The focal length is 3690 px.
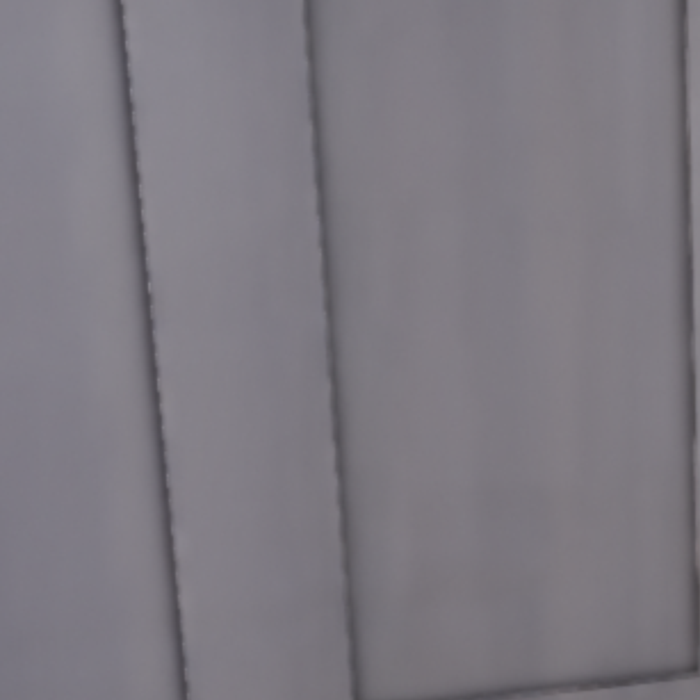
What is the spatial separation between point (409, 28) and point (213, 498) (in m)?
0.32

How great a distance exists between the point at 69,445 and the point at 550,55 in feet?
1.22

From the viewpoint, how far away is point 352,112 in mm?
2125

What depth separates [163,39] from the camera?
6.830ft

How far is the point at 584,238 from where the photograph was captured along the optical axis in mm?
2180

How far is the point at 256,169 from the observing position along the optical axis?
212.6 centimetres

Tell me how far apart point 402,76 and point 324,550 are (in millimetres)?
311

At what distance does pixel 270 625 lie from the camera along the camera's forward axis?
89.26 inches

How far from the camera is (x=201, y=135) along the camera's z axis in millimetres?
2112

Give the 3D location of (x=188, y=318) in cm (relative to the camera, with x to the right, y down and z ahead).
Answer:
(-9.5, -1.9, 216.4)

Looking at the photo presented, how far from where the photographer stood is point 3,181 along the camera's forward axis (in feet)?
6.95

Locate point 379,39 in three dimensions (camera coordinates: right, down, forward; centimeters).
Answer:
(1.7, -17.7, 210.6)

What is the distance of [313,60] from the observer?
210.7cm

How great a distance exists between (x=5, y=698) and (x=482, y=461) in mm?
328

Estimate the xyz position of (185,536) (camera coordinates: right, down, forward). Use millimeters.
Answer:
(-99, 113, 2231)

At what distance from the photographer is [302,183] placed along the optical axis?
6.998ft

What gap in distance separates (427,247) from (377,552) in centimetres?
20.8

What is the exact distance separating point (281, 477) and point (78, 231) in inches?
8.00
